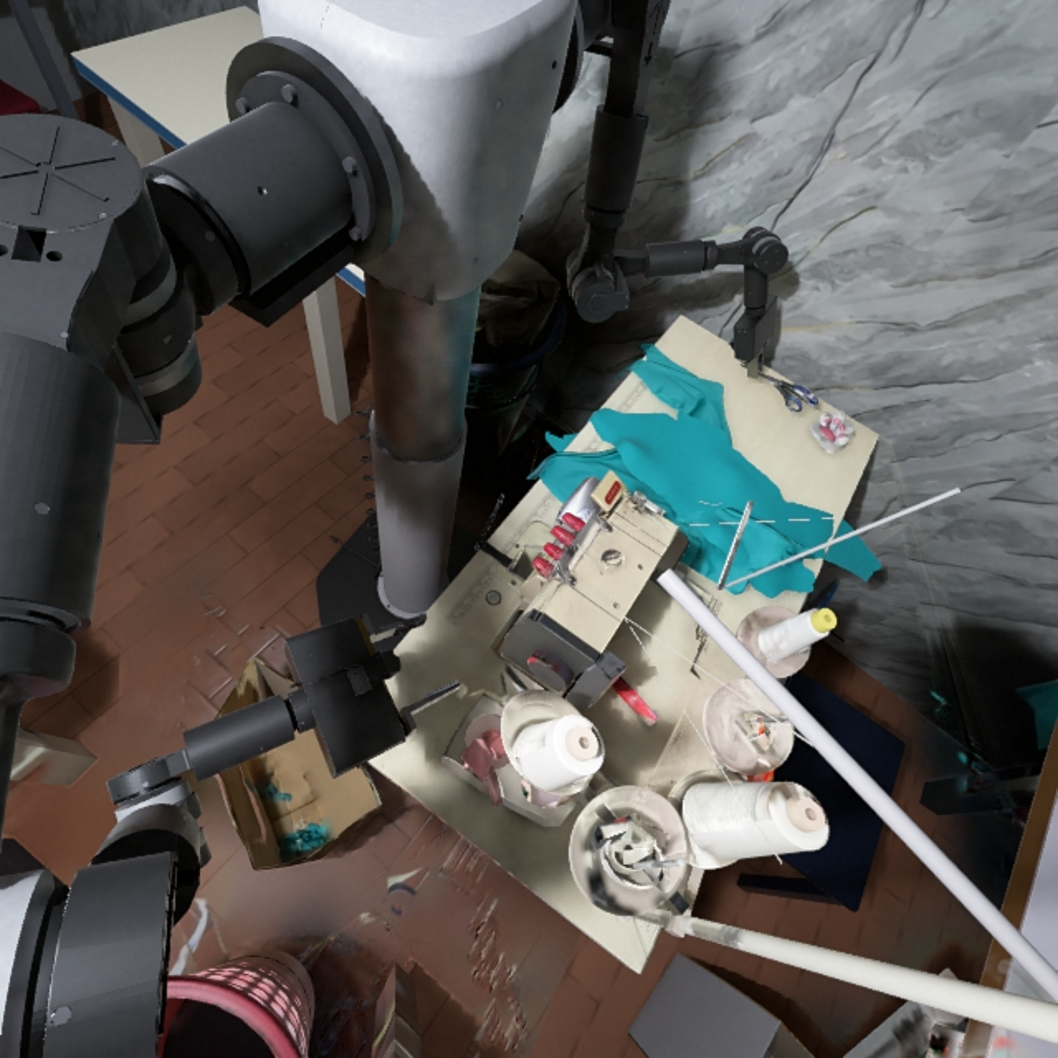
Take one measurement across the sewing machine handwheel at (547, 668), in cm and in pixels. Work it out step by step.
Real size ≈ 6.5 cm
Edges: (530, 658), (570, 681)
Size in pixels = √((570 - 530)² + (681 - 658)²) = 46 px
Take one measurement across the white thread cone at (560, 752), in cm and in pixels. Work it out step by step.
Real size ≈ 5.9 cm
Edges: (547, 722), (574, 781)
Size in pixels = √((574 - 547)² + (781 - 722)²) = 65 px
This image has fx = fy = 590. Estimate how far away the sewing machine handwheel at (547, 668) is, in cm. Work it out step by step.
Depth = focal length · real size / size in pixels = 590 · 6.5 / 46 = 83.4 cm
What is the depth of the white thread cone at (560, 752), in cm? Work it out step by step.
Depth = focal length · real size / size in pixels = 590 · 5.9 / 65 = 53.6 cm
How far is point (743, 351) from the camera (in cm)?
124.2
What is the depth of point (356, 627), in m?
0.634
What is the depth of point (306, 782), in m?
1.504
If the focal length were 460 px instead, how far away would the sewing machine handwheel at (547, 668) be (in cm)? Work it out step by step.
Depth = focal length · real size / size in pixels = 460 · 6.5 / 46 = 65.0 cm
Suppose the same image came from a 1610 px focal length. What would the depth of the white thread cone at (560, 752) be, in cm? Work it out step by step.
Depth = focal length · real size / size in pixels = 1610 · 5.9 / 65 = 146.1 cm
